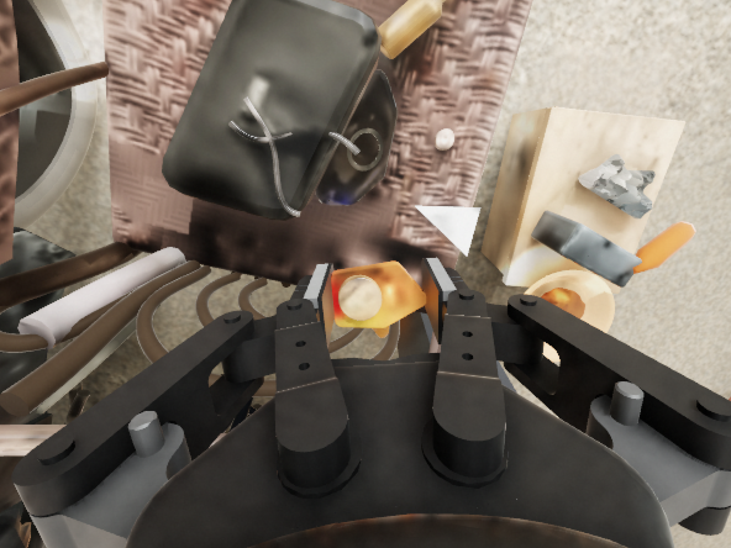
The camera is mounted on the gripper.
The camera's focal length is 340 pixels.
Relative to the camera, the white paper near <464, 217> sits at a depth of 445 mm.
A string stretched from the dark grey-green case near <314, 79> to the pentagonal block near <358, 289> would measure 264 mm.
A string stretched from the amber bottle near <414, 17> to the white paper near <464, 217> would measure 241 mm.
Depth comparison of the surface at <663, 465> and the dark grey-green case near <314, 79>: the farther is the dark grey-green case near <314, 79>.
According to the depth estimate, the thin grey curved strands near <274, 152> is 341 mm from the camera.
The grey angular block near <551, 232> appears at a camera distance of 551 mm.
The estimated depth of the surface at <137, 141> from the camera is 420 mm.
